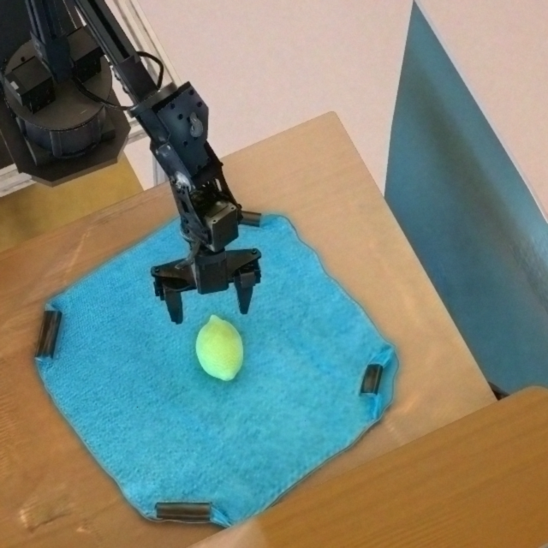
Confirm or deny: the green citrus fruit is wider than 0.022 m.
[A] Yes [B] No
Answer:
A
